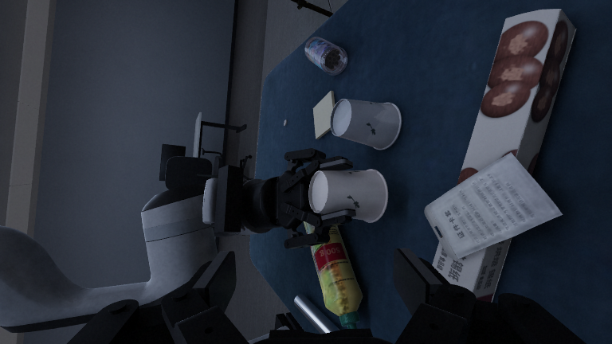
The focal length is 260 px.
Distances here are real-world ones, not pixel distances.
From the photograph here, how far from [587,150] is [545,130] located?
0.103ft

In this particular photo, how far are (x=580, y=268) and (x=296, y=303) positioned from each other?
1.556ft

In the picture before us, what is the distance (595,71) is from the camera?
0.204m

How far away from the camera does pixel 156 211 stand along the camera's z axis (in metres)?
0.367

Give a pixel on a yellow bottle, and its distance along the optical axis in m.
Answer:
[334,283], 0.401 m

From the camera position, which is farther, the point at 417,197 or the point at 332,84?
the point at 332,84

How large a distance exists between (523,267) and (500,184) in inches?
3.39

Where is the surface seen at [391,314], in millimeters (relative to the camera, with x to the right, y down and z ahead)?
(120, 200, 365)

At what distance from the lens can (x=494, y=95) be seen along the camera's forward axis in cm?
22.6

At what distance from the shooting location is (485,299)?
0.247m

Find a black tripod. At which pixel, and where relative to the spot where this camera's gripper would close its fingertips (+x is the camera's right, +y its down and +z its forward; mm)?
[299,2], offset (-35, -805, 1013)

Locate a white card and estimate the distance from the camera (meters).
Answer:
[479, 213], 0.228 meters

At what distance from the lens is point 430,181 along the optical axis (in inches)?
12.83

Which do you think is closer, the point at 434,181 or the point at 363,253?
the point at 434,181

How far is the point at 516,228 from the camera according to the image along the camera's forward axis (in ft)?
0.673

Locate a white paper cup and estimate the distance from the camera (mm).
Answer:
(355,193), 315 mm

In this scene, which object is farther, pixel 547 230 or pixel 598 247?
pixel 547 230

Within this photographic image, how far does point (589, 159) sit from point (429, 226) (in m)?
0.157

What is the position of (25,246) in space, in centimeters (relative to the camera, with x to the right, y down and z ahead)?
(-36.1, 9.6, 33.5)

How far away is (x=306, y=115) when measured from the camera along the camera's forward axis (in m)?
0.653

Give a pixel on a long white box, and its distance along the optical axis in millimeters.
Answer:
[531,88], 204 millimeters

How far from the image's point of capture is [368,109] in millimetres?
357
